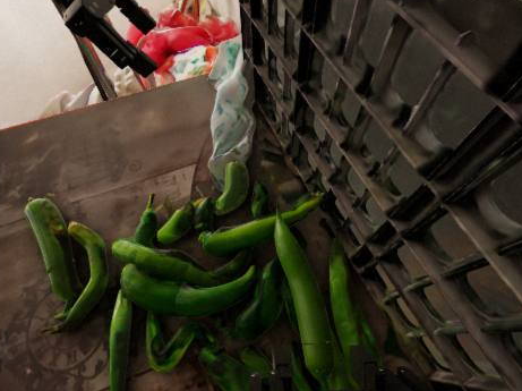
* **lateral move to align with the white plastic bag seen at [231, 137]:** Left by 5.9 centimetres.
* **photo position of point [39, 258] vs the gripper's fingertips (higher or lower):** Higher.
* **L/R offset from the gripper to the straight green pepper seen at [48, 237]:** Left by 23.6 centimetres.
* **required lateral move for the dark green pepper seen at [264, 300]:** Left.
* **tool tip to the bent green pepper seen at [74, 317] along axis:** 10.0 centimetres.
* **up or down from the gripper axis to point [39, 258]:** Up.
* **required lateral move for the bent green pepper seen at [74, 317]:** Left.
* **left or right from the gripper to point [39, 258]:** Left.
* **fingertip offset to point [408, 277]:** Right by 7.7 centimetres, up by 4.1 centimetres, forward by 4.5 centimetres.
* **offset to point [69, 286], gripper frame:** Left by 20.6 centimetres, up by 2.1 centimetres, forward by 10.5 centimetres.
